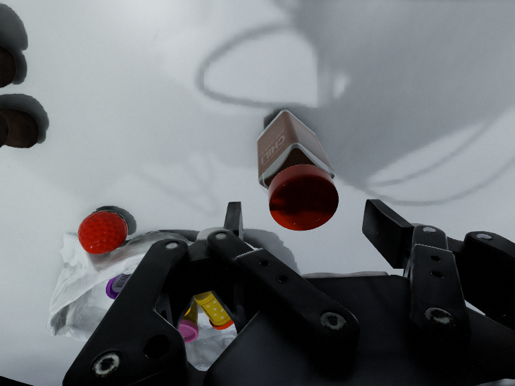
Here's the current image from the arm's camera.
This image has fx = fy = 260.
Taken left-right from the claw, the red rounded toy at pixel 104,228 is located 179 millimetres left.
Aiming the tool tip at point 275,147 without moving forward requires 11 millimetres left and 29 millimetres up.
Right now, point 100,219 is 220 millimetres from the gripper tips.
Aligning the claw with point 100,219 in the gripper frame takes 184 millimetres left and 55 millimetres down.
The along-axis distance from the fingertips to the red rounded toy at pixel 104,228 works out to 102 millimetres.
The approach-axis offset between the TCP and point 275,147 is 49 millimetres.
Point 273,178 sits 26 millimetres from the gripper's fingertips.
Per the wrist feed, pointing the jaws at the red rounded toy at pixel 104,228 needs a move down.
